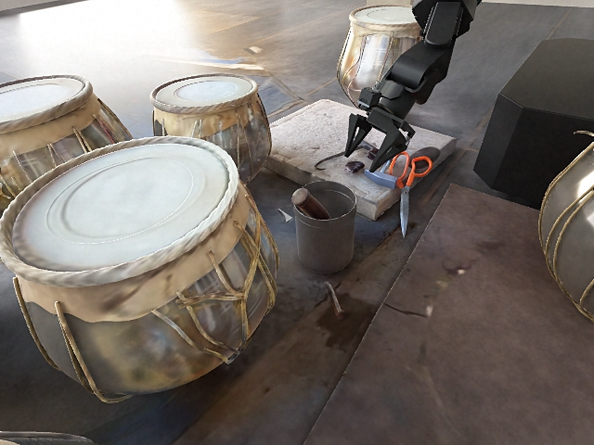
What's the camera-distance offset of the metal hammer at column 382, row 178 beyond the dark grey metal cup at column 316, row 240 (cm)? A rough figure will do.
Along the optical axis, the metal hammer at column 382, row 178 lies beyond the dark grey metal cup at column 316, row 240 by 18 cm.
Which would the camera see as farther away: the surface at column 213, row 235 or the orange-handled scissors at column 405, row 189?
Of the two, the surface at column 213, row 235 and the orange-handled scissors at column 405, row 189, the farther is the orange-handled scissors at column 405, row 189.
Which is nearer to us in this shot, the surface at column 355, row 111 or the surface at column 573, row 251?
Looking at the surface at column 355, row 111 and the surface at column 573, row 251, what sits nearer the lens is the surface at column 573, row 251.
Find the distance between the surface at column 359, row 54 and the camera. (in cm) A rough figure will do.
The surface at column 359, row 54 has a depth from the camera of 106 cm.
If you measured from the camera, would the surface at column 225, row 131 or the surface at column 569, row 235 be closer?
Looking at the surface at column 225, row 131 and the surface at column 569, row 235, what sits nearer the lens is the surface at column 569, row 235.
